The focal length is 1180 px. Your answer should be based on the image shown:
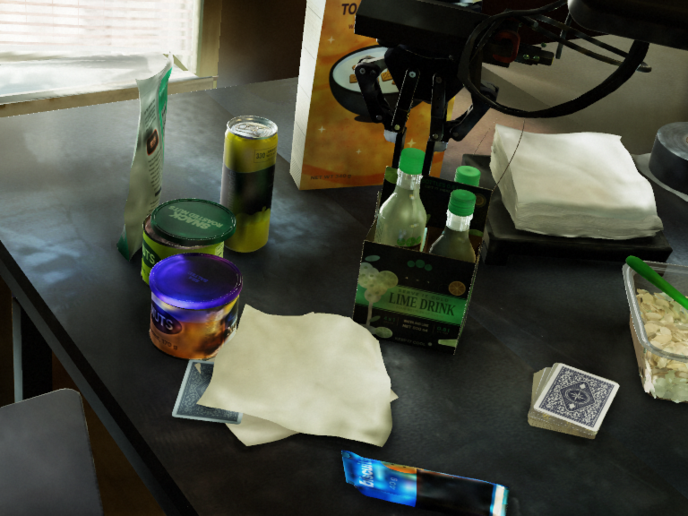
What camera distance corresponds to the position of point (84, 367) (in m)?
1.129

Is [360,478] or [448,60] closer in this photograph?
[360,478]

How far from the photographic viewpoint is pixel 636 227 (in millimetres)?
1372

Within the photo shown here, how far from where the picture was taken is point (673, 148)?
5.221ft

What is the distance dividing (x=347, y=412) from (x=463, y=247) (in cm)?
20.2

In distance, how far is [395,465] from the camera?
1.024 m

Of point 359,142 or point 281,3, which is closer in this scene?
point 359,142

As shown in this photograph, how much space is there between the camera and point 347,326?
1186 millimetres

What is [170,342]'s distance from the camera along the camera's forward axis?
1.131 meters

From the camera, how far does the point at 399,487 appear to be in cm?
100.0

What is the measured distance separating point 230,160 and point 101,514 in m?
0.437

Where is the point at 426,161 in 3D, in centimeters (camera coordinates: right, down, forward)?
(7.9, -9.1, 112.1)

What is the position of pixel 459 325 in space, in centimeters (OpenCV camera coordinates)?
(11.5, 6.8, 117.8)

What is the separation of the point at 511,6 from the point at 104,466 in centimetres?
138.9

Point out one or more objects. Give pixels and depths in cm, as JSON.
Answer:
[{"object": "blue lidded container", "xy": [170, 334], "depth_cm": 112.6}, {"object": "green capped bottle", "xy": [411, 218], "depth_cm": 114.5}, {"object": "yellow drink can", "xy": [252, 170], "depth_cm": 126.2}]

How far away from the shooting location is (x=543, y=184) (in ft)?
4.489

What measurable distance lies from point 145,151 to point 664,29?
801 millimetres

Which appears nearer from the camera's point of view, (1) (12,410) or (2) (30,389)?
(1) (12,410)
